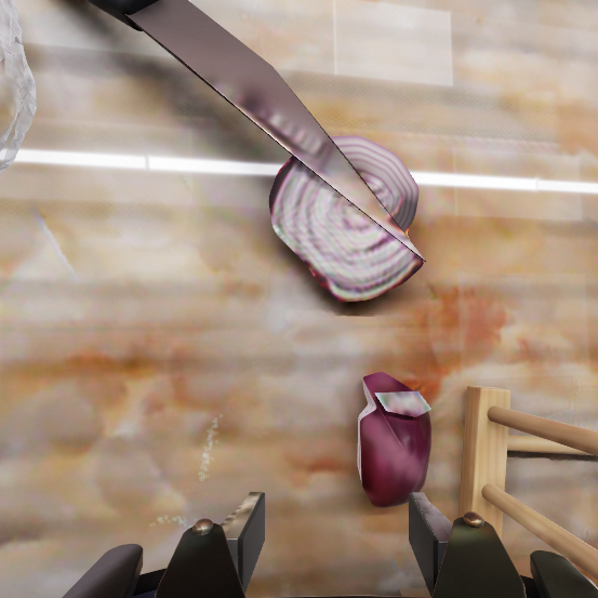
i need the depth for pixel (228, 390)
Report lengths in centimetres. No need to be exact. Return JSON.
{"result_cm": 19}
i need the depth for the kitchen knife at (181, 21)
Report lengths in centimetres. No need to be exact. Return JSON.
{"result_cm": 19}
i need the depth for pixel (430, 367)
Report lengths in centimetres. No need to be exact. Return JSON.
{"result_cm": 20}
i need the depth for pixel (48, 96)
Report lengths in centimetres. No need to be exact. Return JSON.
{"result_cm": 21}
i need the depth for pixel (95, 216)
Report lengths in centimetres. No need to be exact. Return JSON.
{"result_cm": 20}
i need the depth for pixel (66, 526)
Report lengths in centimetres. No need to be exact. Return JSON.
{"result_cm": 17}
